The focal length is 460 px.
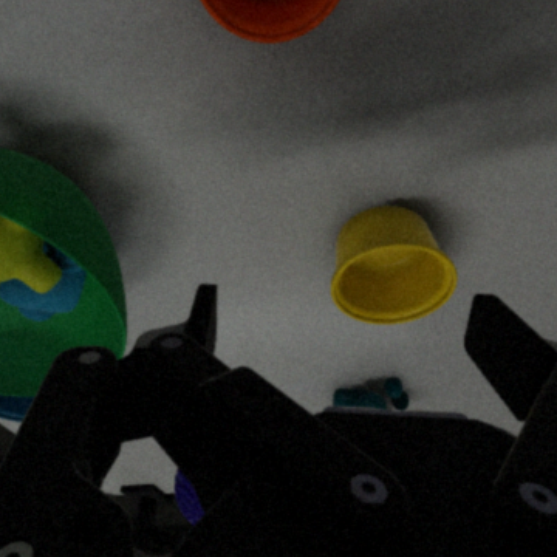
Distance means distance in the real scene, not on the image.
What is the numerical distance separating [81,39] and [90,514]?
190 mm

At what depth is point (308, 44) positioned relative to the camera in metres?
0.190

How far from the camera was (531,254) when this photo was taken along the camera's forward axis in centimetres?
28.6

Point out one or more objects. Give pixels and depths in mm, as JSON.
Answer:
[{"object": "yellow cup", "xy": [393, 290], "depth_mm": 283}]

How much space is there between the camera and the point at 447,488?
0.082 meters

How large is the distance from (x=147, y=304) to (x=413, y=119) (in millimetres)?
211

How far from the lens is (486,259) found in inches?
11.38

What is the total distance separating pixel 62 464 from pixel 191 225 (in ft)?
0.661

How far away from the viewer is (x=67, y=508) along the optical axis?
0.229 feet

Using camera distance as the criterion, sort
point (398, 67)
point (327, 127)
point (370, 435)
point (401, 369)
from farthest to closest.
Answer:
point (401, 369) → point (327, 127) → point (398, 67) → point (370, 435)

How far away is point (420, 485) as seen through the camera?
0.083 metres

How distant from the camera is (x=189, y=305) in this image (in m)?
0.325

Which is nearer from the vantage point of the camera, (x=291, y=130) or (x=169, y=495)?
(x=291, y=130)

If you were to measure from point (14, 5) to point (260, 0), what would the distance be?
0.339 ft

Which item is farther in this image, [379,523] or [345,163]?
[345,163]

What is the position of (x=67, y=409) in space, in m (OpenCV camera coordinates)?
(-0.041, 0.025, 0.089)

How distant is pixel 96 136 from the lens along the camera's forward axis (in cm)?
22.2

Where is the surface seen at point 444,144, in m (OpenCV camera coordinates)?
(0.081, -0.067, 0.228)
